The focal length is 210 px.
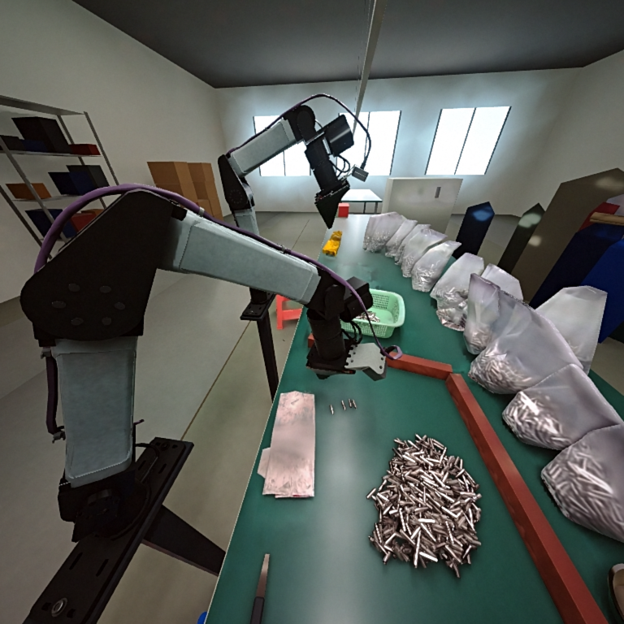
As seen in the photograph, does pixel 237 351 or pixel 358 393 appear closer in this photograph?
pixel 358 393

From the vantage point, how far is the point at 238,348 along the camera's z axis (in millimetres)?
1695

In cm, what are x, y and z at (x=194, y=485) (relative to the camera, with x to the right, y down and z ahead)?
(-53.8, 79.4, 95.8)

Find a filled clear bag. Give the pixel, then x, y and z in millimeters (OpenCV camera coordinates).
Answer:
[516, 352], at (458, 90, 469)

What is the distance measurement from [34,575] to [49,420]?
1.240 metres

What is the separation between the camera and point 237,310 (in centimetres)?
214.5

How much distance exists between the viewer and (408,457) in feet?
1.239

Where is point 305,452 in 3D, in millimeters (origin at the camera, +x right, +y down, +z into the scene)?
(-13, 272, 404)

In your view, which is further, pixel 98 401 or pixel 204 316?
pixel 204 316

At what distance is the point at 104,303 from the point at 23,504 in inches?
61.80

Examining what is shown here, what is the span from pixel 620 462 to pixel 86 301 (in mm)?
652

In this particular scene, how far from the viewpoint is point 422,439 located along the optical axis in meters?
0.412

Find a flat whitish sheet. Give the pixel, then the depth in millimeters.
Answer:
(299, 435), 432 millimeters

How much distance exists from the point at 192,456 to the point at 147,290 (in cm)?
125.1

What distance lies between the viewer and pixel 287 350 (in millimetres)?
1667

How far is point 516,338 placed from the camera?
0.473 m

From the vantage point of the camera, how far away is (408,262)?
1049mm

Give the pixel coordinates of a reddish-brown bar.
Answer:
(557, 581)

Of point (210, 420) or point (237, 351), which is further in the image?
point (237, 351)

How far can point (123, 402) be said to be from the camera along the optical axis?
0.733 feet
